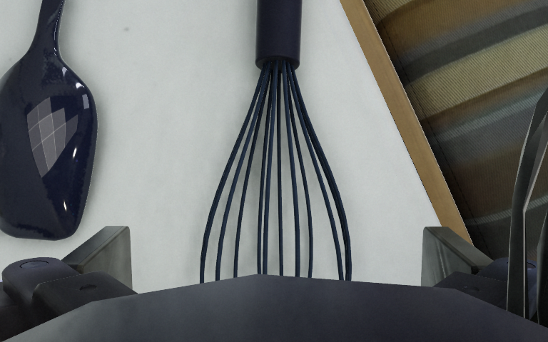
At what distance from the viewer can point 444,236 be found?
0.439 feet

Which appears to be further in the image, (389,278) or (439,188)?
(439,188)

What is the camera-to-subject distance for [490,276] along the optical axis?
9.5 cm

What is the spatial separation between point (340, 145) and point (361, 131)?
1.3 centimetres

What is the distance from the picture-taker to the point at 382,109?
253mm

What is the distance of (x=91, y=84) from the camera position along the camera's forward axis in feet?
0.829

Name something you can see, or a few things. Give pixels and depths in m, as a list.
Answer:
- dark whisk [280, 18]: 0.227 m

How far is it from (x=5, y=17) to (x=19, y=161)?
8.6 centimetres

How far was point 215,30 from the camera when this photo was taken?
10.12 inches

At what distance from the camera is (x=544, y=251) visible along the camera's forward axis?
63mm

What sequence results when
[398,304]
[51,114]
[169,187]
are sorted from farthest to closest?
[169,187]
[51,114]
[398,304]

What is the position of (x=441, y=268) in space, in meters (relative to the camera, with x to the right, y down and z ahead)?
(0.043, 0.025, 0.129)

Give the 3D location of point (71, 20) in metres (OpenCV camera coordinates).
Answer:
(-0.104, -0.077, 0.257)

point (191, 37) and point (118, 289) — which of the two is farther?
point (191, 37)

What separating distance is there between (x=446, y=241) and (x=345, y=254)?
0.292 feet

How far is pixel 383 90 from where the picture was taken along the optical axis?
28.4 centimetres

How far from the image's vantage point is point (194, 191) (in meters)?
0.246

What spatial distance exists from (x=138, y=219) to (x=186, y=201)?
0.98 inches
